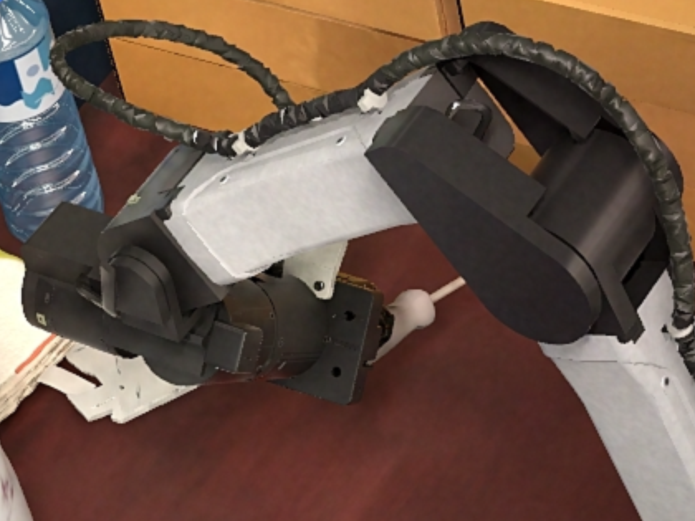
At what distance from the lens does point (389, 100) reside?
1.506 m

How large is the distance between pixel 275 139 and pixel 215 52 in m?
0.157

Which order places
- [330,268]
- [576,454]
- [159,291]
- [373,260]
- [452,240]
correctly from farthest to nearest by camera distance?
[373,260] → [576,454] → [330,268] → [159,291] → [452,240]

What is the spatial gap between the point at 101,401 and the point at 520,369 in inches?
10.05

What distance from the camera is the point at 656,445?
1.520m

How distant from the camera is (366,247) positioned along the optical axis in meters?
2.061

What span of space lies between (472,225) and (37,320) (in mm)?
360

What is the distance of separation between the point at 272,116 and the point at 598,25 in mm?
399

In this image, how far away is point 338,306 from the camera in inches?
69.20

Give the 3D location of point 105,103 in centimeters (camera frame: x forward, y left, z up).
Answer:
(159.4, 11.8, 7.6)

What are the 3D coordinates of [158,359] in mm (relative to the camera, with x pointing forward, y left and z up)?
(1686, 97, -51)

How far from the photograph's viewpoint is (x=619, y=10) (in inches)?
74.37

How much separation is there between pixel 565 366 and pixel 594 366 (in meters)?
0.019

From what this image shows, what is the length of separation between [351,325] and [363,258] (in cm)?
30.2

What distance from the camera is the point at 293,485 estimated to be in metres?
1.924

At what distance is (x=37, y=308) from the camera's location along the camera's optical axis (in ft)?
5.652

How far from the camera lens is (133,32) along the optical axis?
5.478ft

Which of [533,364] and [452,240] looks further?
[533,364]

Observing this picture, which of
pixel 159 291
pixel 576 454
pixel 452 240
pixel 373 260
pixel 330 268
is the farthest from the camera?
pixel 373 260

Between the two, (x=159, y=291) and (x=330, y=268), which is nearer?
(x=159, y=291)

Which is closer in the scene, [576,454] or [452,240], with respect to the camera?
[452,240]

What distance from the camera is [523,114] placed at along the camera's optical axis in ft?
4.941

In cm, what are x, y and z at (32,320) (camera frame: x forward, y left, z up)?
(173.3, 16.6, -3.1)
